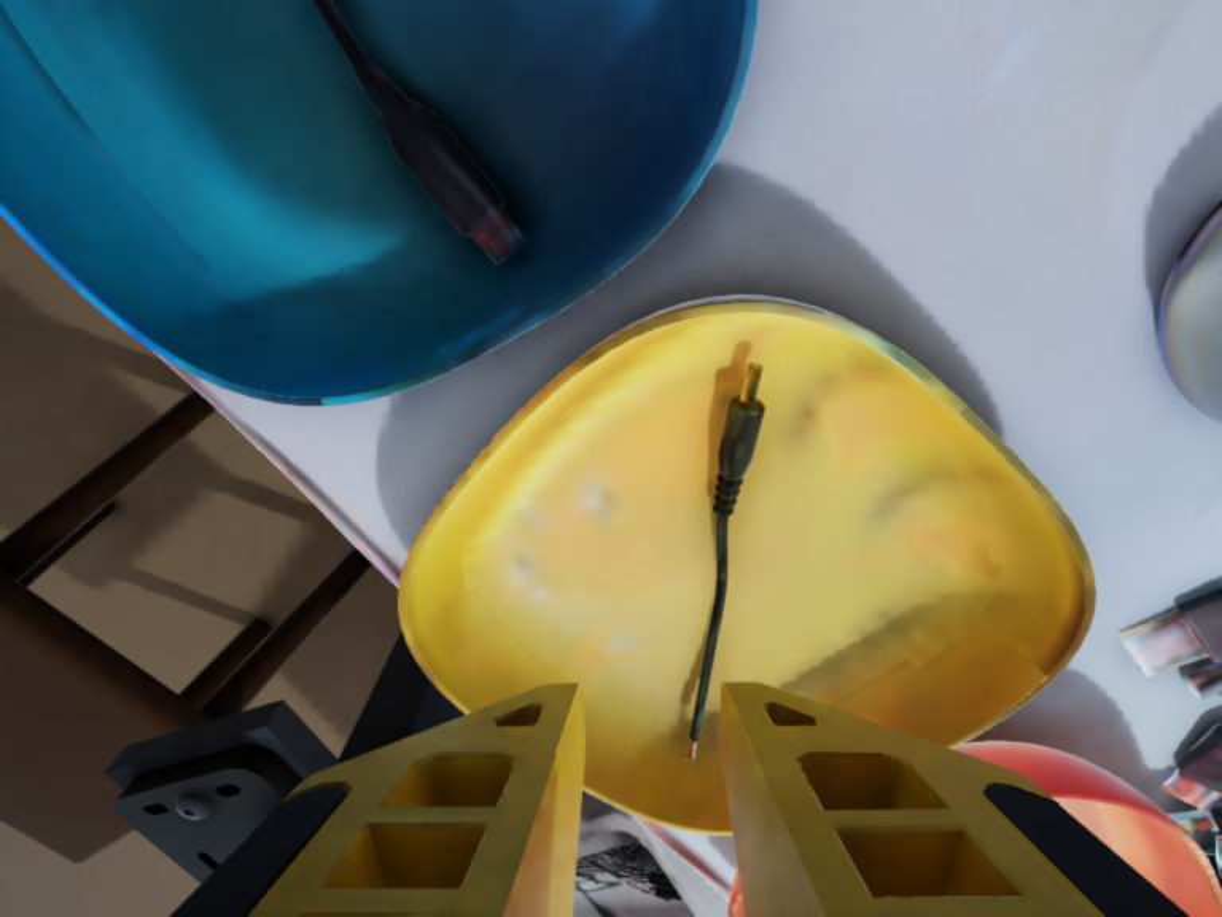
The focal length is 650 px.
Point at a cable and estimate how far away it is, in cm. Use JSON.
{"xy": [463, 177], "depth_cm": 13.0}
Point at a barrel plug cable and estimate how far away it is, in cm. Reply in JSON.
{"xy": [737, 451], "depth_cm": 15.4}
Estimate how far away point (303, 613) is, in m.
0.707
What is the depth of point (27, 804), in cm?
61.0
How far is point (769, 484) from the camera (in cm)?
16.9
